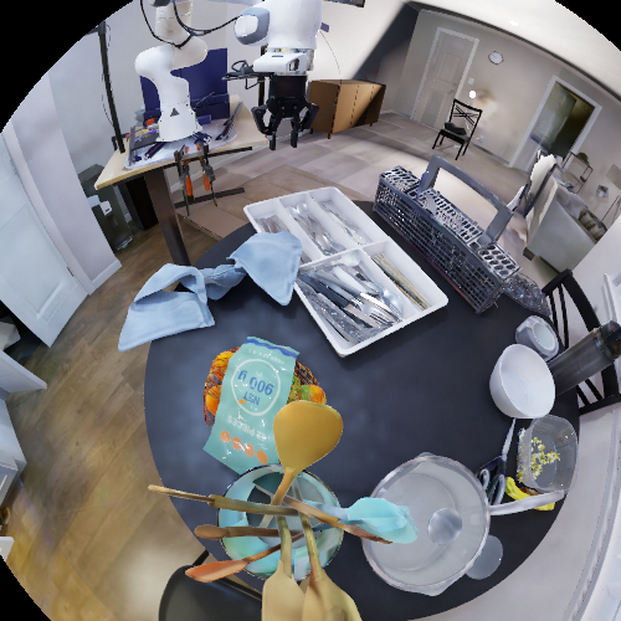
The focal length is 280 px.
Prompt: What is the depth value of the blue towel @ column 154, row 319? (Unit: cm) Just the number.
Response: 53.4

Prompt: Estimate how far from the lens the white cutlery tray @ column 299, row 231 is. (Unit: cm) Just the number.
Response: 66.6

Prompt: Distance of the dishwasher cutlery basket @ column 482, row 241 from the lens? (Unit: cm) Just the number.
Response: 56.0

